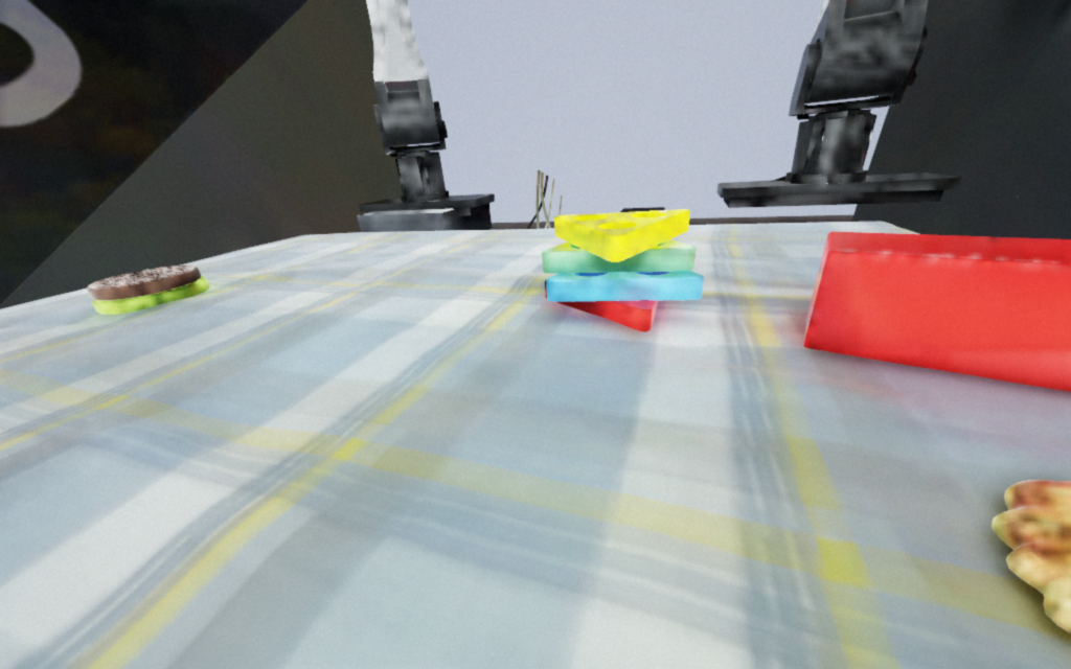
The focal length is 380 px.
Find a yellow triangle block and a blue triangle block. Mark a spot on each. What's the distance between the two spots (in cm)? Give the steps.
Yellow triangle block: at (634, 236), depth ≈ 11.7 cm
Blue triangle block: at (677, 286), depth ≈ 12.5 cm
Gap across the image ≈ 2.2 cm
Depth gap = 12.5 − 11.7 = 0.8 cm
Distance = √(gap across the image² + depth gap²) = √(2.2² + 0.8²) = 2.3 cm
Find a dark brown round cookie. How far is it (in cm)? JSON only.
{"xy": [140, 280], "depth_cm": 19.3}
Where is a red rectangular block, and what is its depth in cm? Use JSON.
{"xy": [999, 320], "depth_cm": 8.4}
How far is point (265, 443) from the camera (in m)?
0.09
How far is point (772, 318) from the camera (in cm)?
12.8
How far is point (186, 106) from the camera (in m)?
0.09
